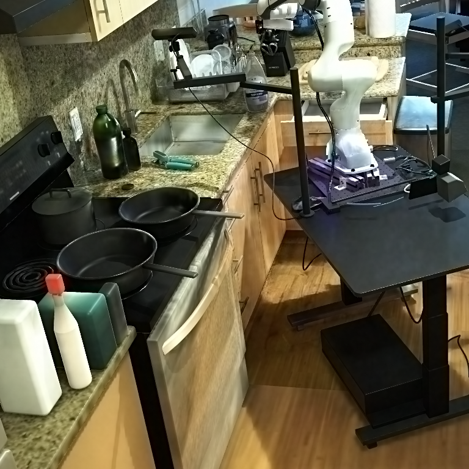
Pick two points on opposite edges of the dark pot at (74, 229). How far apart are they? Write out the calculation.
Actual size ~ 18.2 cm
Edge pixels: (41, 230), (95, 217)
Size in the image = sqrt((95 - 41)**2 + (230 - 217)**2) = 56 px
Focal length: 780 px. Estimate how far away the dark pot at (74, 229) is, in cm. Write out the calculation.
Depth = focal length * actual size / size in the image = 780 * 18.2 / 56 = 253.5 cm
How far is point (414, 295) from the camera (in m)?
3.609
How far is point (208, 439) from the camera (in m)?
2.619
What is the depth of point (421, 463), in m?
2.706
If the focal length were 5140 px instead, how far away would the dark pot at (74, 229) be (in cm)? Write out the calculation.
Depth = focal length * actual size / size in the image = 5140 * 18.2 / 56 = 1670.5 cm
